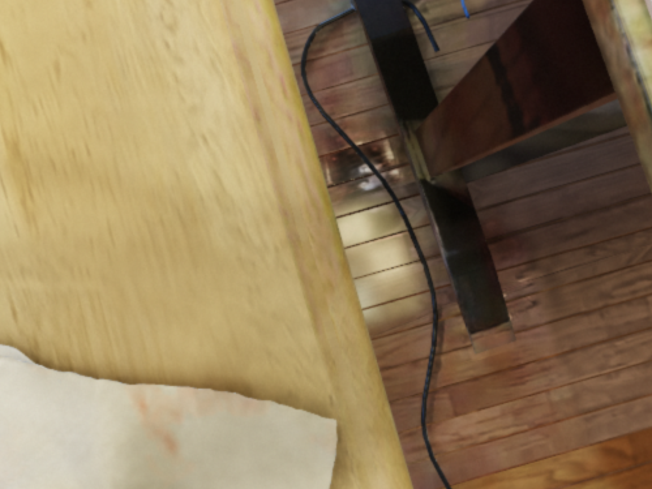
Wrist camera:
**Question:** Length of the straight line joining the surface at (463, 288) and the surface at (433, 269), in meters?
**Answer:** Around 0.133 meters

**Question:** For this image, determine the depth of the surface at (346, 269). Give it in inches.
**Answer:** Around 9.6 inches

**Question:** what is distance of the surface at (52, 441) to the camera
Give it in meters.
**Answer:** Around 0.233 meters

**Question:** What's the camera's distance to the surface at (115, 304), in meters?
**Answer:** Around 0.237 meters

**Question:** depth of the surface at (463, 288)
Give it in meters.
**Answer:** Around 1.014 meters

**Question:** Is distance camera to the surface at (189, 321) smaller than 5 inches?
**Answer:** No

